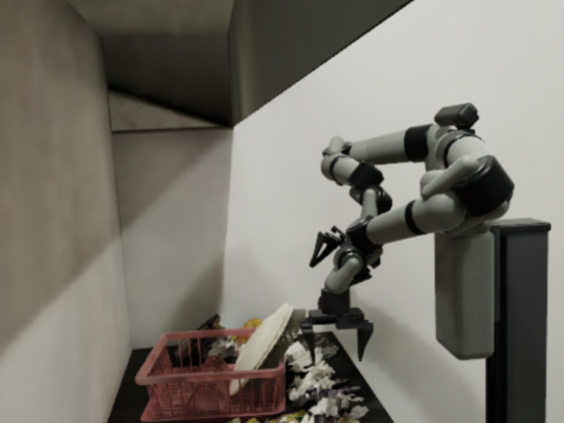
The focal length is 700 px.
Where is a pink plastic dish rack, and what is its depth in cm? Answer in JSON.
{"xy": [197, 376], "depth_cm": 145.9}
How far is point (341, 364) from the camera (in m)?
1.860
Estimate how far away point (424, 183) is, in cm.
158.2
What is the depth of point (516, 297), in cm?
157.1
